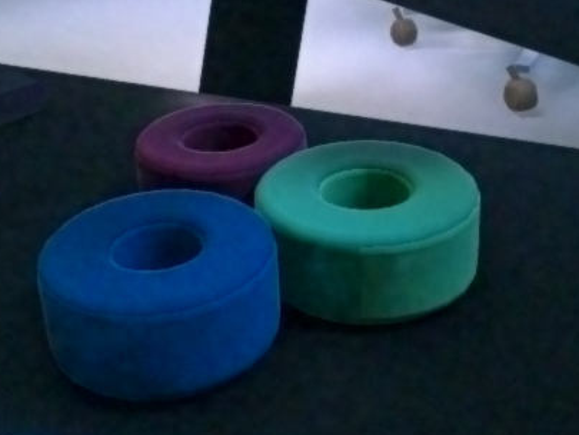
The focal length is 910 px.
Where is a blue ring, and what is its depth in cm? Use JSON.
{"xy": [119, 328], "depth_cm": 12.2}
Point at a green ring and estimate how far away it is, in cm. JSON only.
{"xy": [385, 256], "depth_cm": 13.5}
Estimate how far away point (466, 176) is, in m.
0.151
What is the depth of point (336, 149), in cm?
16.3
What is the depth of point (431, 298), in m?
0.140
